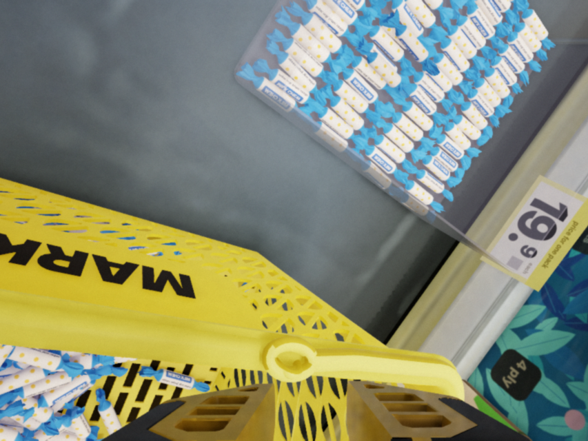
Query: Distance of the spot at pixel (129, 21) from the lens?
A) 15.3 centimetres
B) 32.0 centimetres
C) 67.1 centimetres
D) 140.6 centimetres
Result: B
Query: Tell me which of the spot at pixel (583, 284) and the spot at pixel (159, 417) sits nearer to the lens.
A) the spot at pixel (583, 284)
B) the spot at pixel (159, 417)
Result: B
Query: Give me the range from the camera to the spot at pixel (294, 352).
A) 19.6 centimetres
B) 13.5 centimetres
C) 28.3 centimetres
Result: A
Query: Depth-wise, which is further back, the spot at pixel (140, 296) or the spot at pixel (361, 125)?
A) the spot at pixel (140, 296)
B) the spot at pixel (361, 125)
Result: B
